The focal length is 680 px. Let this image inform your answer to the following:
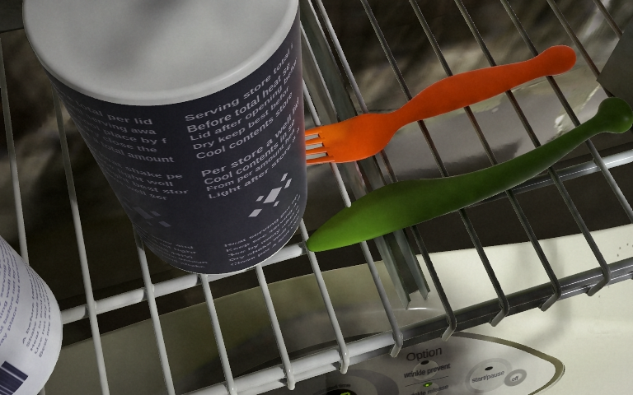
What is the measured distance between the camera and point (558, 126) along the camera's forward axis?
91.2 cm

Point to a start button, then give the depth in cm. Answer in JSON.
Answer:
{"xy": [496, 373], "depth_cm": 50.9}

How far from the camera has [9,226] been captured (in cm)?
72.3

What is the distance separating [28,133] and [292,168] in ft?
1.396

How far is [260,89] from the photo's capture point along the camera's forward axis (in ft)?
0.665

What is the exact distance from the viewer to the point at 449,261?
0.495 m

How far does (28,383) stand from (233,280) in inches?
31.15

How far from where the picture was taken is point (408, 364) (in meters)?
0.484

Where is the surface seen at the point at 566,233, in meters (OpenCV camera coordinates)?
(0.508, 0.073, 1.374)

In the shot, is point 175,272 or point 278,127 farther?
point 175,272

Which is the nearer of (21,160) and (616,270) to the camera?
(616,270)

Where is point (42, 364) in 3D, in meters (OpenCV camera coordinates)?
(-0.110, 0.067, 0.272)

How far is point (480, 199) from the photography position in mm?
318

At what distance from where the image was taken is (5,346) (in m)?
0.242

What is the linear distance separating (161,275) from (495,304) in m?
0.724

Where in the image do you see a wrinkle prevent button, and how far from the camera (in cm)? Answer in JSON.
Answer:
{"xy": [419, 370], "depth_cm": 48.9}

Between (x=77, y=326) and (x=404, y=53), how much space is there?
66.7 centimetres

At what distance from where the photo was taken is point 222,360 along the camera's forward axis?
290 mm

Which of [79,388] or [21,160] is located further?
[21,160]
